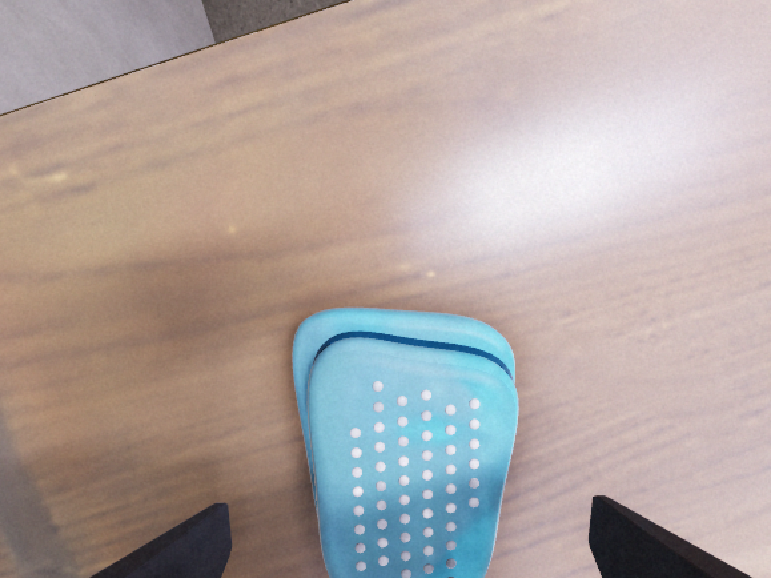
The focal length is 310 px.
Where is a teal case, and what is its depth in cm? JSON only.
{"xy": [398, 540], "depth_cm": 8.6}
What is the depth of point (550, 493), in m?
0.111
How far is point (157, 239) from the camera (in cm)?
10.1
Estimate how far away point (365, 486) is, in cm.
8.4
